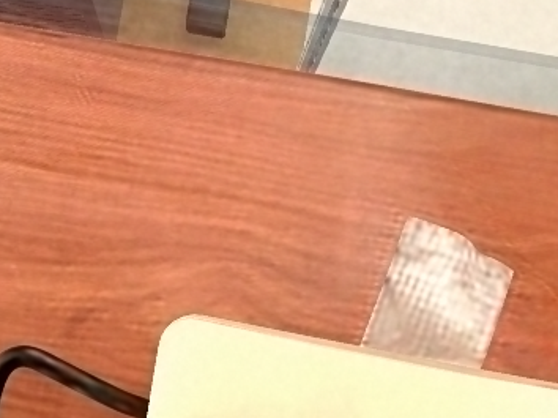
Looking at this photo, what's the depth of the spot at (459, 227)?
About 25.2 cm from the camera.
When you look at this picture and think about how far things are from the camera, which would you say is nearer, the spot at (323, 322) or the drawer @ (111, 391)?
the drawer @ (111, 391)
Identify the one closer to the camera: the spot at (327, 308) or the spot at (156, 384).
It looks like the spot at (156, 384) is nearer.
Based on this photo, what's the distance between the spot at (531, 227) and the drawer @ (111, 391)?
Just about 18.2 cm.
